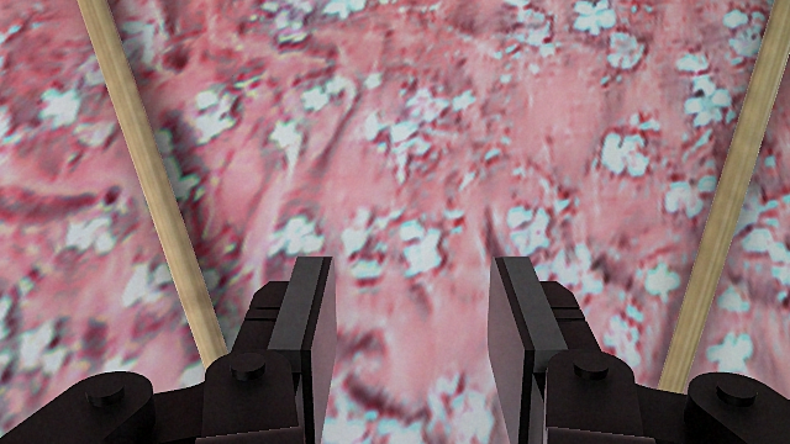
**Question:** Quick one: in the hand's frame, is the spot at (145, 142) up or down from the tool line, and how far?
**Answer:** up: 1.5 centimeters

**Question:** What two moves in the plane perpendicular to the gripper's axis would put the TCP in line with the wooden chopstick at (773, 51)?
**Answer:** right: 9.6 centimeters, up: 3.7 centimeters

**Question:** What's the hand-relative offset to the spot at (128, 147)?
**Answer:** left: 7.3 centimeters, up: 1.4 centimeters, forward: 6.5 centimeters

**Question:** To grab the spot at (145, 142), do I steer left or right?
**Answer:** left

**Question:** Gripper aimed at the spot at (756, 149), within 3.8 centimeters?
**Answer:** no

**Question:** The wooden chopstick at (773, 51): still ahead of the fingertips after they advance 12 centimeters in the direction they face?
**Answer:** no

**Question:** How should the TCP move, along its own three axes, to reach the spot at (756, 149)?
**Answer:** right: 9.0 centimeters, up: 1.4 centimeters, forward: 6.3 centimeters

